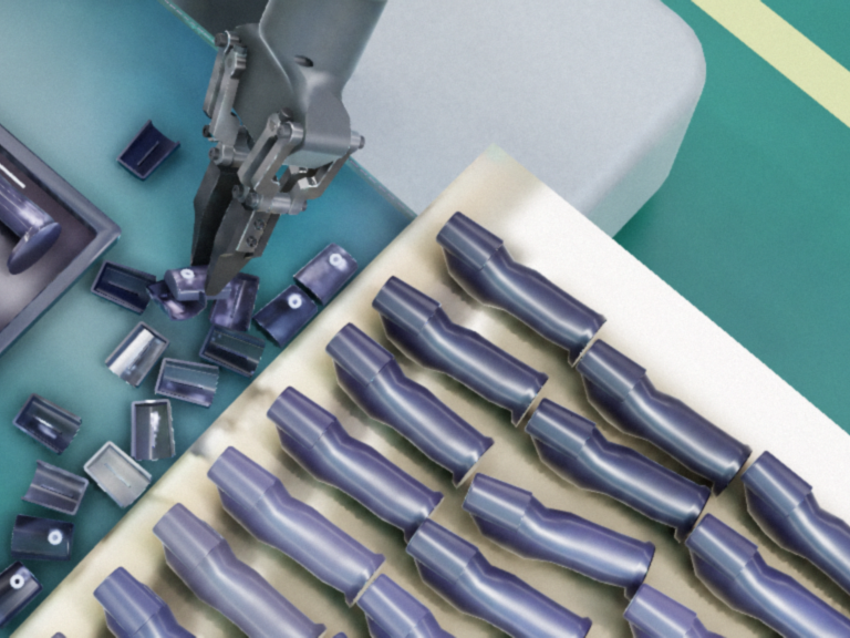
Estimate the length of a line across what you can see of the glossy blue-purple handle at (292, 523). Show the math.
Real span ≈ 2.5 cm
Opposite edges: (274, 548), (306, 504)
Span in pixels = √((306 - 274)² + (548 - 504)²) = 54 px
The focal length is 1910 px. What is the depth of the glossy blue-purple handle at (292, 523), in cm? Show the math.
Depth = focal length × real span / span in pixels = 1910 × 2.5 / 54 = 88.4 cm
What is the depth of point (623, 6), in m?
1.620
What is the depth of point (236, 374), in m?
0.951
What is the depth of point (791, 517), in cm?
88.7
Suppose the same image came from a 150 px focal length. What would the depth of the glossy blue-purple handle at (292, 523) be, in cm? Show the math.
Depth = focal length × real span / span in pixels = 150 × 2.5 / 54 = 6.9 cm
